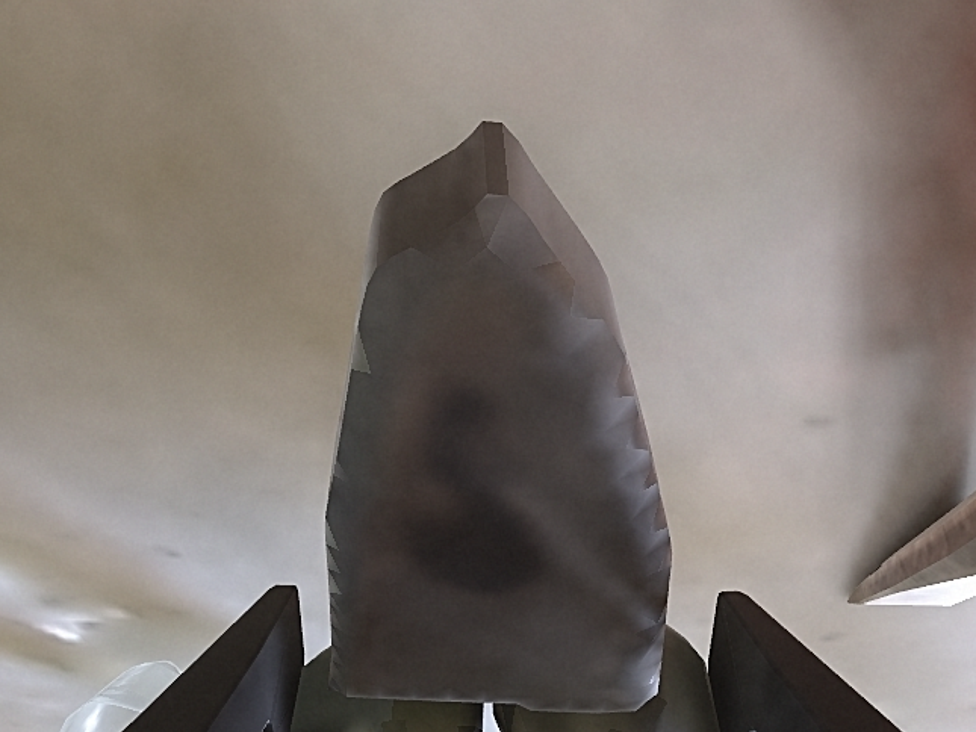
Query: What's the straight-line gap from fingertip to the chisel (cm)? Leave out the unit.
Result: 11.8
